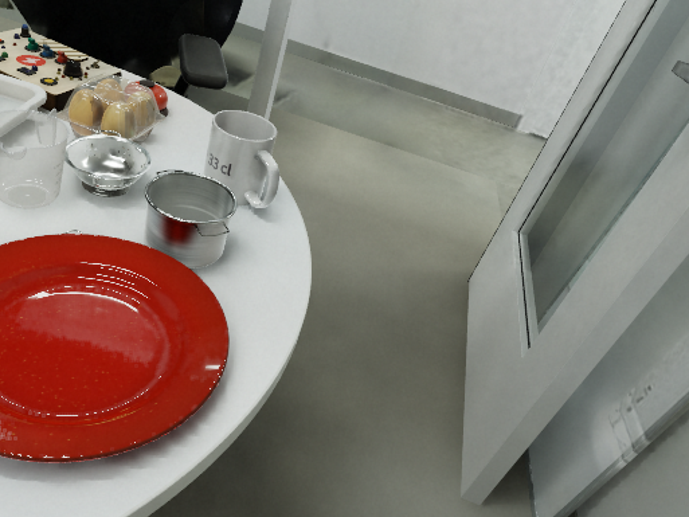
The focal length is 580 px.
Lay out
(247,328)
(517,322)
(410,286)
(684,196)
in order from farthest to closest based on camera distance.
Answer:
1. (410,286)
2. (517,322)
3. (684,196)
4. (247,328)

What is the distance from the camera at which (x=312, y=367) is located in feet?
5.134

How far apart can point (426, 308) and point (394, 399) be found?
1.434ft

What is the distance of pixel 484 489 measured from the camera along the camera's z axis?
1351 millimetres

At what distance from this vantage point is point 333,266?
194.9 centimetres

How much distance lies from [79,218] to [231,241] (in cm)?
17.1

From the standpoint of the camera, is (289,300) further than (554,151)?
No

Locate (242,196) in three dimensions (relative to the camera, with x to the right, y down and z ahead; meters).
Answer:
(-0.130, -0.079, 0.731)

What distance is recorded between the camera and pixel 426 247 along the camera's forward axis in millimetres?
2218

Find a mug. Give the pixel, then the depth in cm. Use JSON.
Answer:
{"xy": [251, 157], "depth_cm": 69.9}

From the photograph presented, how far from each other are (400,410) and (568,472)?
412 mm

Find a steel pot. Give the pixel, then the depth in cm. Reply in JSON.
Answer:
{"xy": [194, 234], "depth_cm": 58.7}

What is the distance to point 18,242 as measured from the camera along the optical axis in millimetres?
537

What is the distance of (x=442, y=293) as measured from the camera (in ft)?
6.615

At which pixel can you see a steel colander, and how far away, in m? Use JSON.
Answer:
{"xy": [106, 153], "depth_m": 0.706}

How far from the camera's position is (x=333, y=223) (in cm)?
215.8

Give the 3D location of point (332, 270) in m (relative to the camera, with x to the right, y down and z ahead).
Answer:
(-0.042, 0.040, 1.929)

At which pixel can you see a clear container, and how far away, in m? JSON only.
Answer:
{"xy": [36, 134], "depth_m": 0.624}

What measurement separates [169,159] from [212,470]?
2.468 feet

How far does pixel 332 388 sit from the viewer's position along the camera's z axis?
1.528 m

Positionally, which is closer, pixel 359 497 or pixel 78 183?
pixel 78 183
